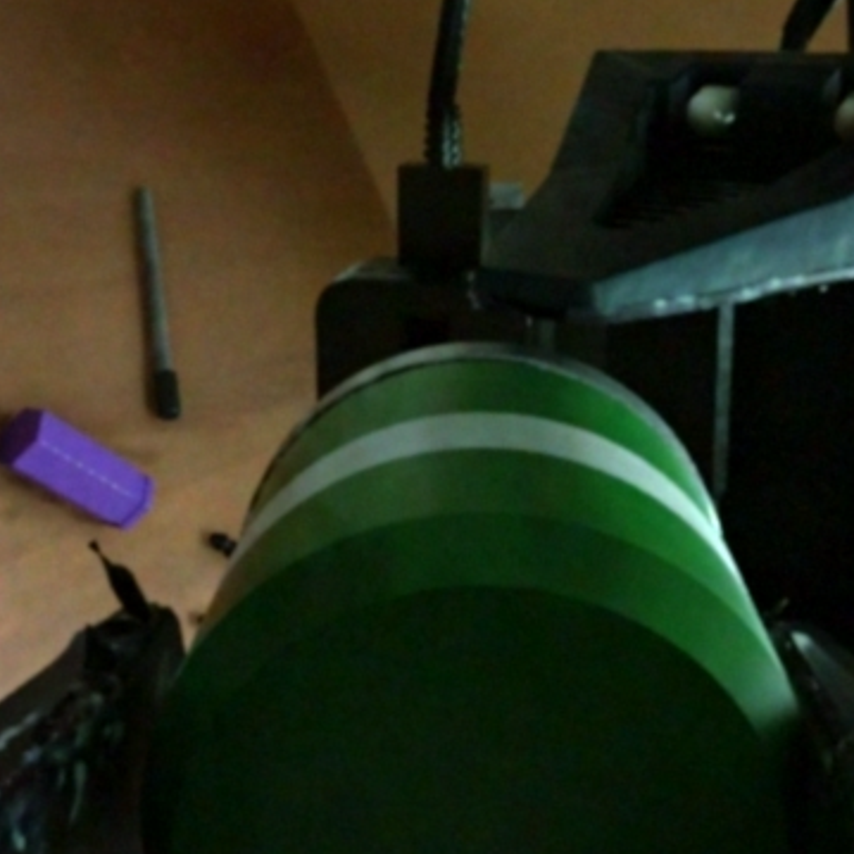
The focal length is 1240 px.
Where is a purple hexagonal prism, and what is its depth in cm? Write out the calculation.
Pixel: (110, 495)
Endpoints: (5, 428), (147, 509)
Size in the image = √((147 − 5)² + (509 − 428)²) = 163 px
Actual size ≈ 6.8 cm
Depth = focal length × actual size ÷ size in the image = 1240 × 6.8 ÷ 163 = 51.7 cm
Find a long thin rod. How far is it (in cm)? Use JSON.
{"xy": [162, 379], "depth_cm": 60.6}
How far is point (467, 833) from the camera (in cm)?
7.8
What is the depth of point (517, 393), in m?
0.10
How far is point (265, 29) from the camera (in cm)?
87.3
